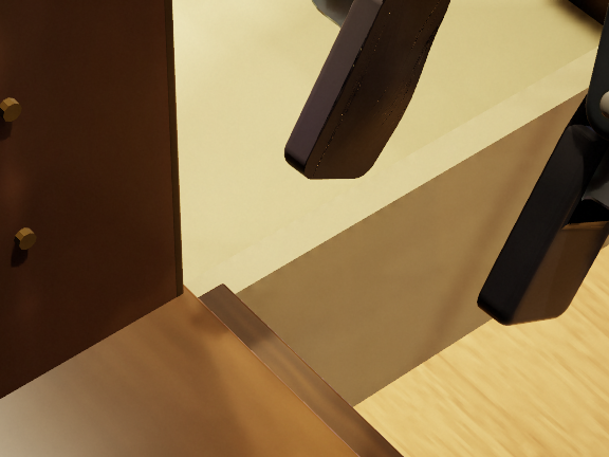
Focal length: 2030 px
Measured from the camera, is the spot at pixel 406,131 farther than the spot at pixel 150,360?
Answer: Yes
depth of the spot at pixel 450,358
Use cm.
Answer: Approx. 182.1 cm
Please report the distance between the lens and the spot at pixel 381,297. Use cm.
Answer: Approx. 53.0 cm
